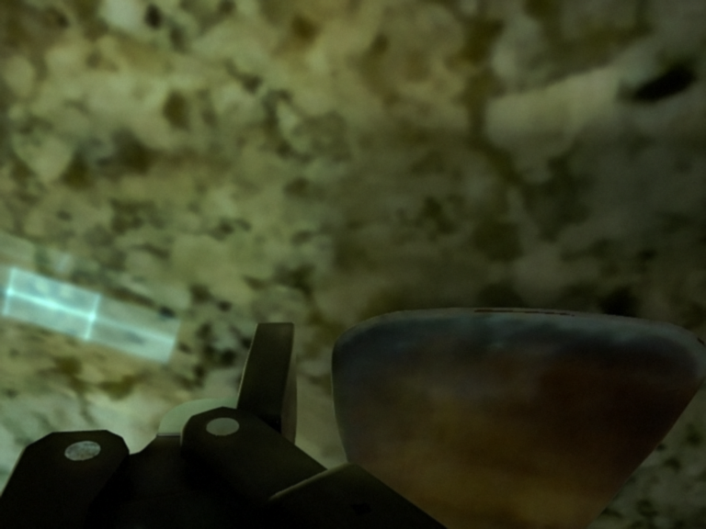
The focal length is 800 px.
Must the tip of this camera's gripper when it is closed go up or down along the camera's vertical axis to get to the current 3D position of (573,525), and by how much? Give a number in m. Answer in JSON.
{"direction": "down", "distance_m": 0.048}

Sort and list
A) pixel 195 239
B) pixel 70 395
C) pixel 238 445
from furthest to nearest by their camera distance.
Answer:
pixel 70 395, pixel 195 239, pixel 238 445

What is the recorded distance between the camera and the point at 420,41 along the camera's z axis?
0.147 meters

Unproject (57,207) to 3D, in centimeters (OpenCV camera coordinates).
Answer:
(-6.1, -1.2, 16.7)

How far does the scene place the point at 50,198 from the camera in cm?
16.6

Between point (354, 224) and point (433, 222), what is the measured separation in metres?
0.016

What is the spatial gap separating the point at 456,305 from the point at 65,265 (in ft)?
0.281

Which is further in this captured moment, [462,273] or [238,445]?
[462,273]

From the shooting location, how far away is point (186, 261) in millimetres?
173

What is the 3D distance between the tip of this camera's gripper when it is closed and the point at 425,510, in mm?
54

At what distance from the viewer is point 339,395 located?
0.538ft

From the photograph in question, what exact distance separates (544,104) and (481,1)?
0.024 meters

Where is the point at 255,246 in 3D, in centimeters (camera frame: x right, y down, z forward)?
(-2.1, -0.4, 17.1)

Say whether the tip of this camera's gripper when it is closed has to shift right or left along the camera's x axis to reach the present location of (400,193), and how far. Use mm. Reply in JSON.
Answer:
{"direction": "left", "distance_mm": 22}

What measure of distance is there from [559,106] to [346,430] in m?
0.080

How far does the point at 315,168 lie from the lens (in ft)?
0.528

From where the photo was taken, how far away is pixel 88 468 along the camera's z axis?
104mm

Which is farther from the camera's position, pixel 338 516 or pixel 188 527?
pixel 188 527

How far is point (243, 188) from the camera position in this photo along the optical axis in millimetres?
164

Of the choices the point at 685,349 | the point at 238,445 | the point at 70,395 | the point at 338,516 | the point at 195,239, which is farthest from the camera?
the point at 70,395

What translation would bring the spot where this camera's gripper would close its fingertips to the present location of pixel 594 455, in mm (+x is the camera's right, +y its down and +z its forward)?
(22, 25, 8)

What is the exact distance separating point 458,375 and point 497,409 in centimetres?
1.5

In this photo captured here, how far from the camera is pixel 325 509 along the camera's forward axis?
90mm

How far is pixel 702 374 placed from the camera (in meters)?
0.153

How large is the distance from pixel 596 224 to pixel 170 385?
0.104 metres

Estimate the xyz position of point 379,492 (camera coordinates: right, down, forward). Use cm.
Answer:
(0.3, 2.6, 9.3)

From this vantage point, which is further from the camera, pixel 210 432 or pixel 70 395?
pixel 70 395
